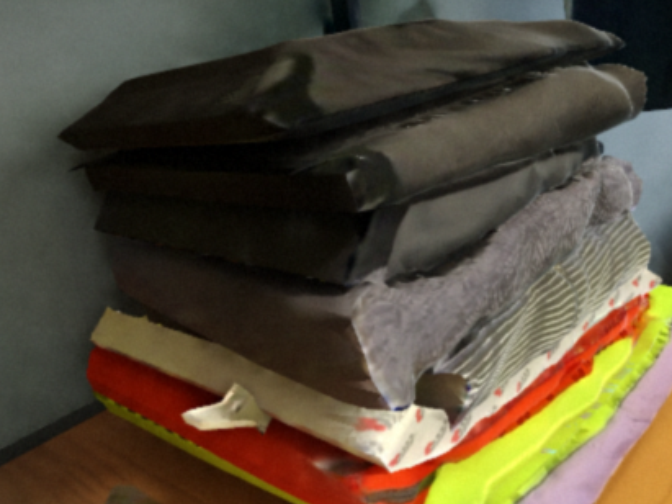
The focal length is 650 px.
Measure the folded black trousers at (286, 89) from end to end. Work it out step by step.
Physical size: about 29.6 cm
Edge pixels: (67, 126), (614, 35)
Size in the image = sqrt((614 - 67)^2 + (126 - 35)^2) = 555 px
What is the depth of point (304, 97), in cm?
23.2
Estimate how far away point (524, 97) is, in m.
0.284
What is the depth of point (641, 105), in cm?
36.8
